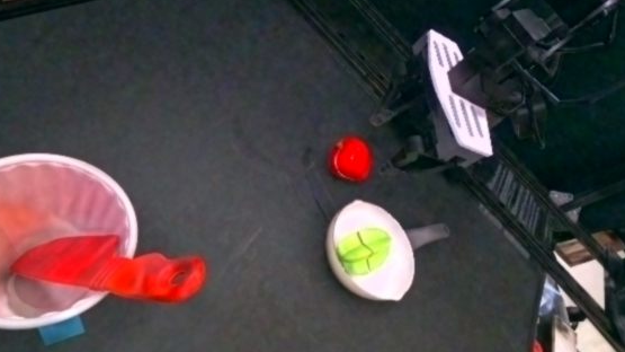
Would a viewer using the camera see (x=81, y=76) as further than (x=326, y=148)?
No

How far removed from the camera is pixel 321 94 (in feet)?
1.862

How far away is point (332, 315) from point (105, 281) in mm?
259

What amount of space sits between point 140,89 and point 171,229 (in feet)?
0.553

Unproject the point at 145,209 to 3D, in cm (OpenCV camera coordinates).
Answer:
(-16.2, 3.2, 34.1)

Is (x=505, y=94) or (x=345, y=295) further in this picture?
(x=345, y=295)

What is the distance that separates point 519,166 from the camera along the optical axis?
76.3 centimetres

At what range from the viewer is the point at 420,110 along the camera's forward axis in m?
0.609

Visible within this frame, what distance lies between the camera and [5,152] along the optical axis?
301mm

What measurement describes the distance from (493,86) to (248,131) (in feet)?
0.890

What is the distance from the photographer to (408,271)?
44.7 centimetres

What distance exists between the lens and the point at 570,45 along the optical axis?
677 millimetres

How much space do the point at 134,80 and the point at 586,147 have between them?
2.616ft

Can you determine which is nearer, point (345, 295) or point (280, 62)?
point (345, 295)

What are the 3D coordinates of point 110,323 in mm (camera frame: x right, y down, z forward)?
(-165, 119, 281)

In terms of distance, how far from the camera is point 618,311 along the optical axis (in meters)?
0.664

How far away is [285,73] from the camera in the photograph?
0.546 metres
